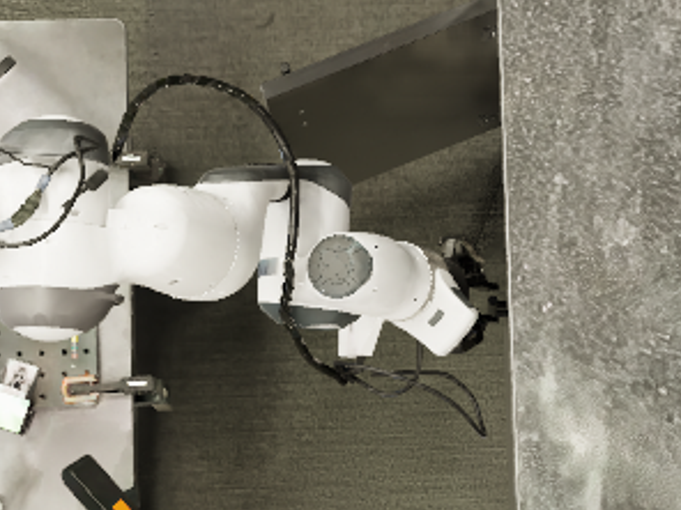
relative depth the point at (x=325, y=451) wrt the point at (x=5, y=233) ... 1.26 m
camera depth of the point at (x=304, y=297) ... 2.90 m
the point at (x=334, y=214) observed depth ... 2.94 m
